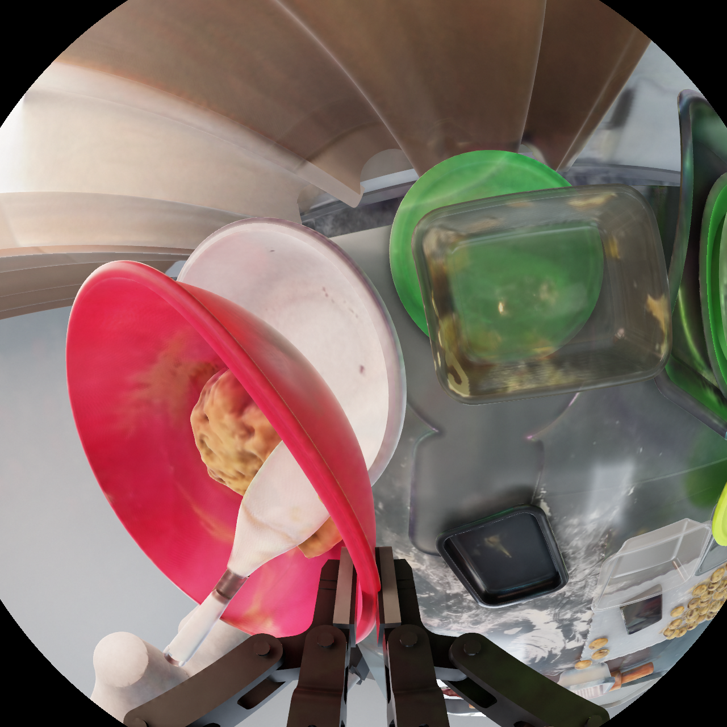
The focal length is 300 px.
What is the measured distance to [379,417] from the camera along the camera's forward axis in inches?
10.79

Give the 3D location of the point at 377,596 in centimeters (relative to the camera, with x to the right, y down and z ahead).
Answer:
(0.5, 7.9, 8.0)

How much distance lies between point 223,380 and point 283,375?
0.10 m

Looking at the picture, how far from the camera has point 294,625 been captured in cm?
13.9

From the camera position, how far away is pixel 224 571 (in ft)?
0.61

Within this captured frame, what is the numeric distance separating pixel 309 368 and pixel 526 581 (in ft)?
1.37

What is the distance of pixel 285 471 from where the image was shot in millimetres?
148

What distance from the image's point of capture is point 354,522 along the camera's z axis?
7.3 centimetres

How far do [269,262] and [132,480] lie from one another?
24.7 centimetres

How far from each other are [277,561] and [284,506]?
9.5 cm

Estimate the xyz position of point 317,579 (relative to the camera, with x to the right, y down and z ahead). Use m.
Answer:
(-0.032, 0.148, 0.165)

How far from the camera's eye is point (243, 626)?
145 millimetres

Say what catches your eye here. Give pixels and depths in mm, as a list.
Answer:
- white spatula [284,500]: 147 mm
- translucent rectangular dish [510,283]: 219 mm
- black plastic tray [516,547]: 282 mm
- clear box [623,580]: 223 mm

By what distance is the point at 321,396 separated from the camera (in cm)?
10.7

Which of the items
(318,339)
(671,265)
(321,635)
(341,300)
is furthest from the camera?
(318,339)

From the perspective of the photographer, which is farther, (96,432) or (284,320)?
(284,320)

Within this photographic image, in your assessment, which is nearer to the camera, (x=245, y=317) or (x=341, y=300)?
(x=245, y=317)

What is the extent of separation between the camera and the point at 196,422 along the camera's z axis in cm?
17.6
